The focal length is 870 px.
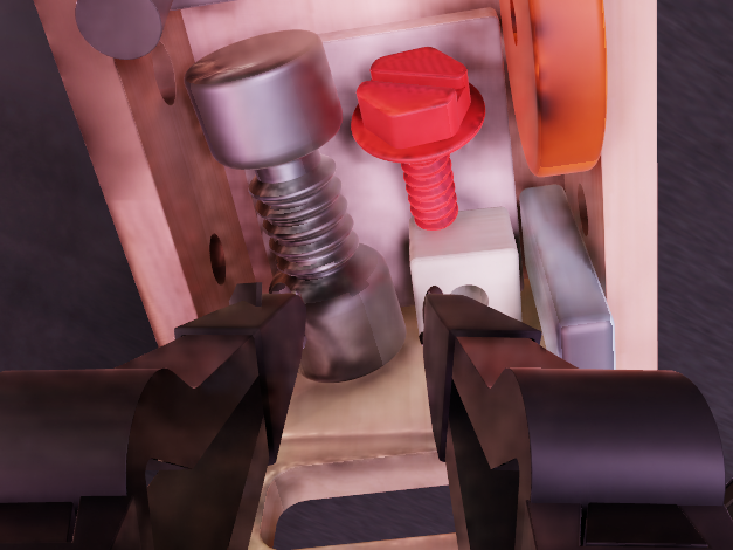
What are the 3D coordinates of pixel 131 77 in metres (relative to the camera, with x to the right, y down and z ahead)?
(-0.051, -0.043, 0.190)

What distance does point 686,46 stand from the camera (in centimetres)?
24.8

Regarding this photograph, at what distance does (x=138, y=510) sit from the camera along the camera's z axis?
8.9 centimetres

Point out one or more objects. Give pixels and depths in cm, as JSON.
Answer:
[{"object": "silver-grey toy", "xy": [347, 301], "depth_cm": 23.1}, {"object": "red slotted screw", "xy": [400, 125], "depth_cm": 20.6}, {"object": "grey block", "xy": [564, 255], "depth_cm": 22.1}, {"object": "orange wheel", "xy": [559, 22], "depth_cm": 16.2}]

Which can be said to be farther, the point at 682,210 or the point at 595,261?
the point at 682,210

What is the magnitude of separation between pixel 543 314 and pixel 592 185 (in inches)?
1.54

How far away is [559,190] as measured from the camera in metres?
0.252

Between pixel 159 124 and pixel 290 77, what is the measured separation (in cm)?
3.3

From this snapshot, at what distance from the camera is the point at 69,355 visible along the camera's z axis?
31.3 centimetres

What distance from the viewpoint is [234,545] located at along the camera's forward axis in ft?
0.409

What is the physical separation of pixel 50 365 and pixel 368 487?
0.149 m

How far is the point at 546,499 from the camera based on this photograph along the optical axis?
0.084 m

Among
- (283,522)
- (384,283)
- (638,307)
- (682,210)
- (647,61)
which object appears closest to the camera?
(647,61)

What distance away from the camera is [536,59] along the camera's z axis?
166mm

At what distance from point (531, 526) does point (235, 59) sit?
0.157 meters

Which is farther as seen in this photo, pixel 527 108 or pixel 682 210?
pixel 682 210

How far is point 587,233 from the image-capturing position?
0.758 ft

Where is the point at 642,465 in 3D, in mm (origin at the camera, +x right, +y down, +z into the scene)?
(27, 18, 83)
